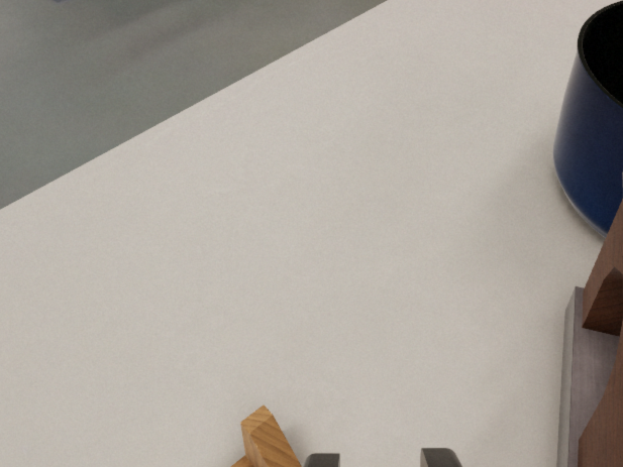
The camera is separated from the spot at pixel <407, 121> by 18.7 in.
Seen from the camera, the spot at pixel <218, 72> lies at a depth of 72.3 in.
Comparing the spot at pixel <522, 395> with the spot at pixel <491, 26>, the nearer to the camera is the spot at pixel <522, 395>.
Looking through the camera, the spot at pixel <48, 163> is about 62.3 in away.
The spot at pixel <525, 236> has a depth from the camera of 15.7 in.
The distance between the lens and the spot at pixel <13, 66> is 73.0 in.
